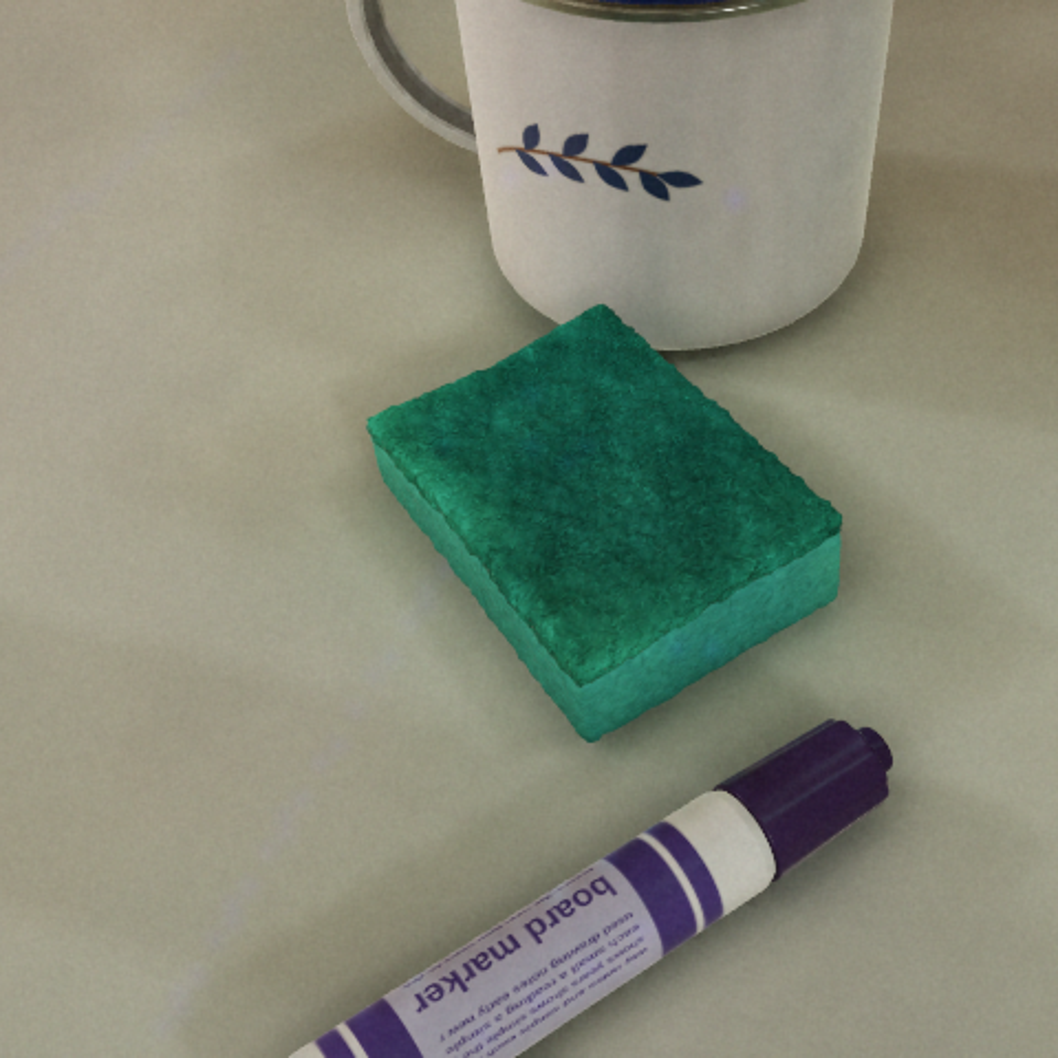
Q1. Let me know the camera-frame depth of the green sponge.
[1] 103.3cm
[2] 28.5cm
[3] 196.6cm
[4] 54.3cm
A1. [2]

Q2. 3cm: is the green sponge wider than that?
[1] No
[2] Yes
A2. [2]

